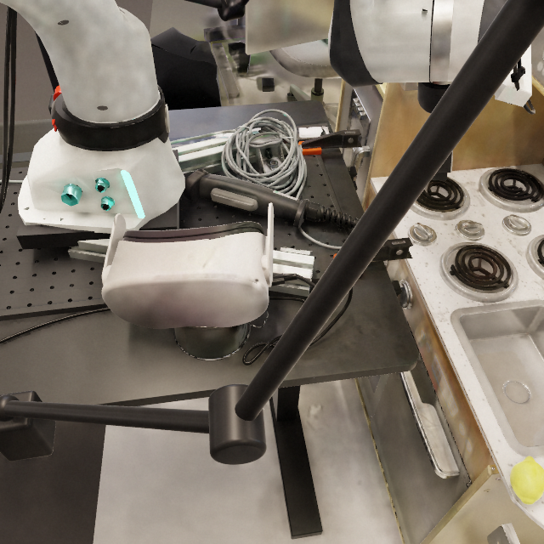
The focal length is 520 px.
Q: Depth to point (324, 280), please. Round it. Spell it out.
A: twenty-seven centimetres
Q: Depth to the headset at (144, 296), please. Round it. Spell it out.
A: fifty-four centimetres
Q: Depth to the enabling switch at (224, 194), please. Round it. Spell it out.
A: seventy-six centimetres
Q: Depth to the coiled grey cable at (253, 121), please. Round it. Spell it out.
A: eighty-two centimetres
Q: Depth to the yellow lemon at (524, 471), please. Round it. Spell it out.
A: sixty-five centimetres
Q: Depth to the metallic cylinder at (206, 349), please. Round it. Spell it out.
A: sixty-two centimetres
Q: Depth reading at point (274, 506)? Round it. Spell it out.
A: one hundred eighteen centimetres
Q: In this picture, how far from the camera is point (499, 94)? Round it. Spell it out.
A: sixty-three centimetres
